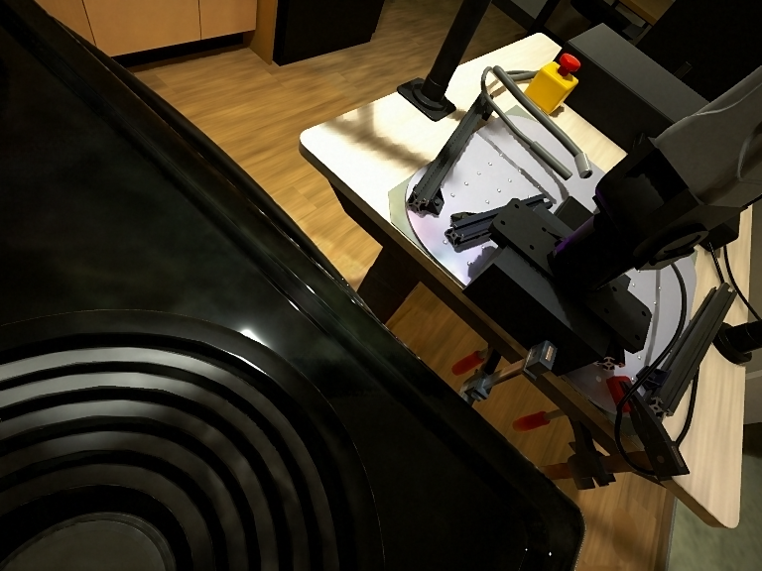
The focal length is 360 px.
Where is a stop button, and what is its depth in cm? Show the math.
Location: (544, 96)
Edges: (540, 69), (569, 93)
Apparent size = sqrt((569 - 540)^2 + (93 - 69)^2) = 38 px
Real size ≈ 7.2 cm
Distance = focal length * real size / apparent size = 360 * 7.2 / 38 = 68.2 cm
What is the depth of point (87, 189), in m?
0.205
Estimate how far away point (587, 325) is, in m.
0.367
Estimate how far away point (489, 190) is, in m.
0.535
